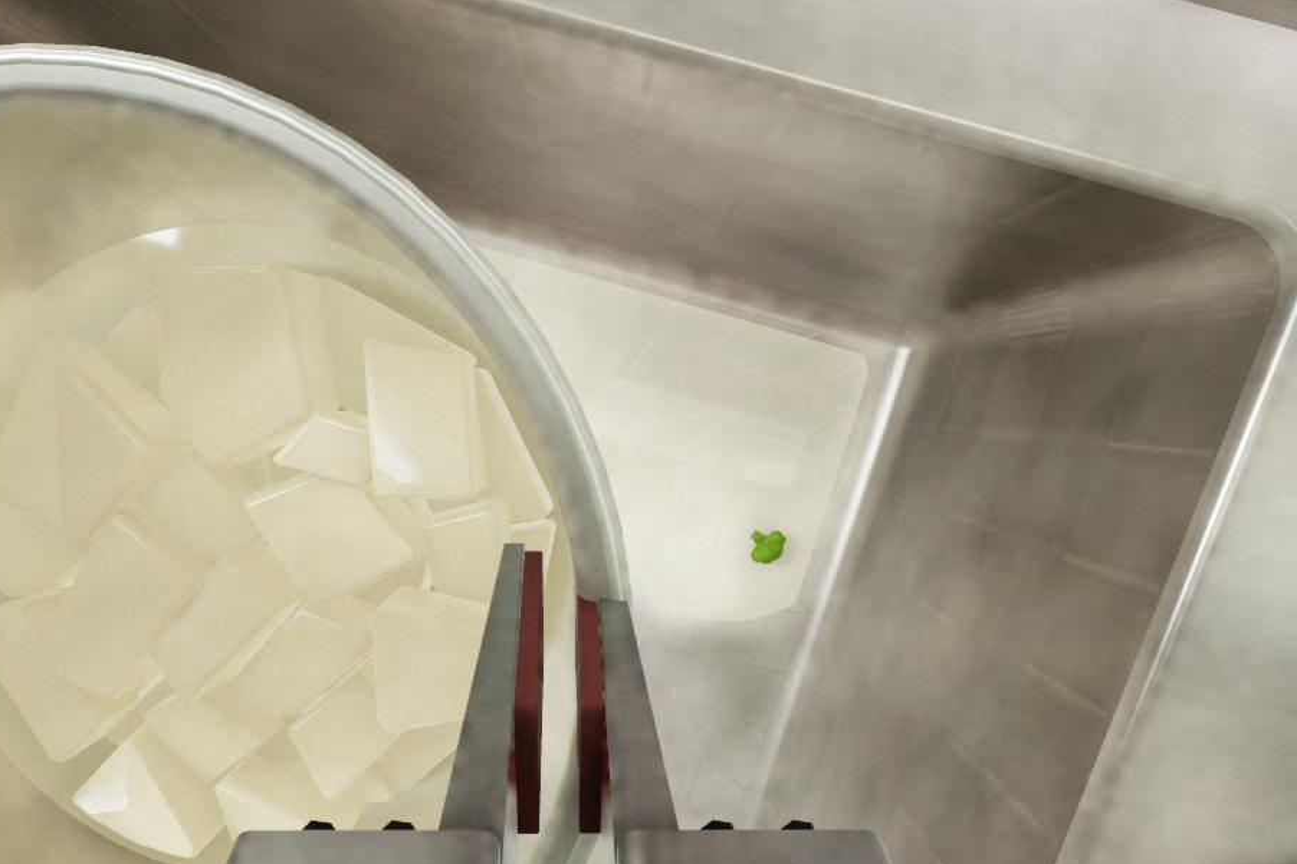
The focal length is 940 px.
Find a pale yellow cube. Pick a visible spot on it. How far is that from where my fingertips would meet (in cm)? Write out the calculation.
Where the fingertips would meet: at (559, 608), depth ~ 16.1 cm
Pale yellow cube: at (105, 604), depth ~ 21.0 cm
Ahead = object depth - fingertip depth = 21.0 - 16.1 = 4.9 cm
Right of the fingertips ~ -10.2 cm
Down from the fingertips ~ 0.2 cm
Distance = sqrt(ahead**2 + right**2 + down**2) = sqrt(4.9**2 + (-10.2)**2 + 0.2**2) = 11.3 cm
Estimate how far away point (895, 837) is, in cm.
45.3
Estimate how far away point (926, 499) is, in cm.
53.5
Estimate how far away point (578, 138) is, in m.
0.398
